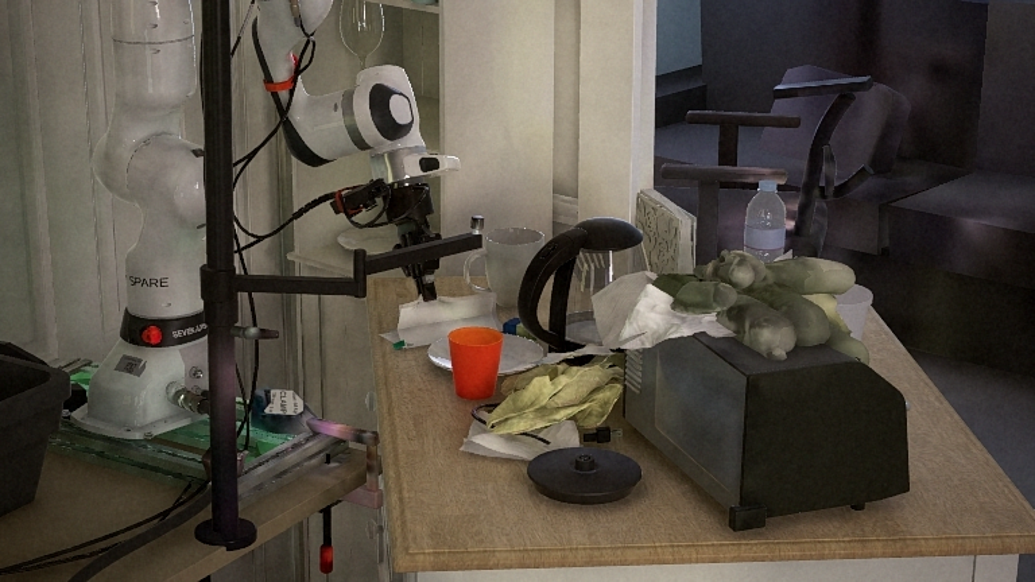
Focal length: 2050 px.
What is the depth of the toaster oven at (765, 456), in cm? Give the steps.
True span ≈ 20.6 cm
Edge pixels: (764, 526), (767, 358)
Span in pixels = √((767 - 764)² + (526 - 358)²) = 168 px
Distance from the camera = focal length × true span / span in pixels = 2050 × 20.6 / 168 = 251.4 cm
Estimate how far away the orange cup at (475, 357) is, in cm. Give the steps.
True span ≈ 10.8 cm
Edge pixels: (475, 327), (475, 400)
Span in pixels = 400 - 327 = 73 px
Distance from the camera = focal length × true span / span in pixels = 2050 × 10.8 / 73 = 303.3 cm
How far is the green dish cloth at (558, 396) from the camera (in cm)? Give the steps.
True span ≈ 17.1 cm
Edge pixels: (497, 407), (623, 386)
Span in pixels = √((623 - 497)² + (407 - 386)²) = 128 px
Distance from the camera = focal length × true span / span in pixels = 2050 × 17.1 / 128 = 273.9 cm
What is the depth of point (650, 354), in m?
2.693
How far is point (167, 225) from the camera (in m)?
2.768
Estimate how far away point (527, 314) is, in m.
2.960
